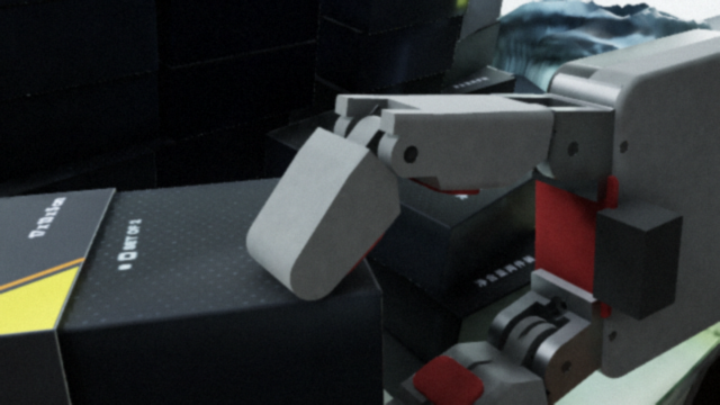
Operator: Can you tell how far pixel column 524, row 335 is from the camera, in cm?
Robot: About 32.6 cm.
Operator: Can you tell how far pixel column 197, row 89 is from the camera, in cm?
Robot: It's roughly 50.1 cm from the lens.
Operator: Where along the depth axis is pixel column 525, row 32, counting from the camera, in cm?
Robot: Roughly 116.0 cm from the viewpoint.
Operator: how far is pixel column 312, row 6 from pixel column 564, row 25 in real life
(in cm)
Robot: ~70.8 cm
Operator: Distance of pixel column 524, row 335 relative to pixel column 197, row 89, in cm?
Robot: About 29.0 cm.
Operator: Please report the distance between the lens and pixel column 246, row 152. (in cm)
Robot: Close to 56.3 cm.
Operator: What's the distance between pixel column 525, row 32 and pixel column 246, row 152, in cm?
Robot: Just about 73.2 cm.
